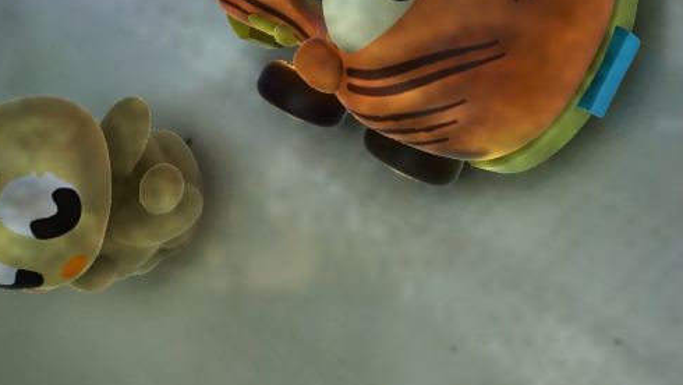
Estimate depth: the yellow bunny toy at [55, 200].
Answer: 0.265 meters.
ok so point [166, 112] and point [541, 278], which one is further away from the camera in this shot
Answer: Point [166, 112].
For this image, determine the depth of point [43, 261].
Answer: 0.275 meters.
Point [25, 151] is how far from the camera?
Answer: 0.262 meters.
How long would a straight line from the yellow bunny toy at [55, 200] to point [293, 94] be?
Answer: 0.076 meters.
